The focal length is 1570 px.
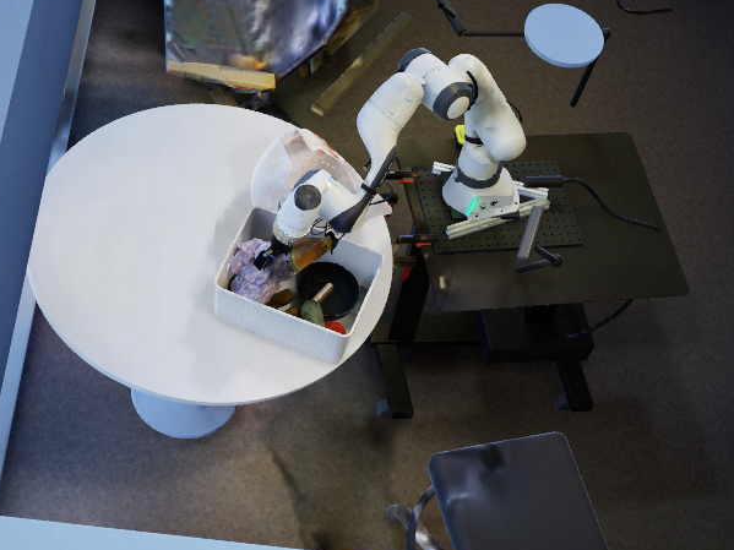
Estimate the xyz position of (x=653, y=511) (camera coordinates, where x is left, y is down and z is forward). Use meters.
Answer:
(-0.900, 0.742, 4.915)

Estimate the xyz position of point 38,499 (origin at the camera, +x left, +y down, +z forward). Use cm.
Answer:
(95.8, 65.4, 457.3)

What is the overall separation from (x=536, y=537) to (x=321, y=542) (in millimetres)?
867

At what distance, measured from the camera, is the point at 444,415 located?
498.2 centimetres

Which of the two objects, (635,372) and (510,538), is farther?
(635,372)

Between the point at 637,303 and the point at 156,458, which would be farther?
the point at 637,303

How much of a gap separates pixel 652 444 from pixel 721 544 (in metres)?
0.387

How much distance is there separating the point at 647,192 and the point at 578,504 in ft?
3.499

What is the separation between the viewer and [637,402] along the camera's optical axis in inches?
202.49

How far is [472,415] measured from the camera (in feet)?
16.406

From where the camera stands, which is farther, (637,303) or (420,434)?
(637,303)

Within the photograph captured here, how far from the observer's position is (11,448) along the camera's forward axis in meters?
4.651

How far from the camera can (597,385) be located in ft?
16.911

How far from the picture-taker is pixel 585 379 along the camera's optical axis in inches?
199.33

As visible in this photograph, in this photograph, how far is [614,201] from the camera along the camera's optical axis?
4.636 metres

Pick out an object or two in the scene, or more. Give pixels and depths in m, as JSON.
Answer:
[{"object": "seat", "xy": [509, 516], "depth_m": 4.026}]

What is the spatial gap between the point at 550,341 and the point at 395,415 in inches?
22.21

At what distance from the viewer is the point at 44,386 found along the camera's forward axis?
15.718ft
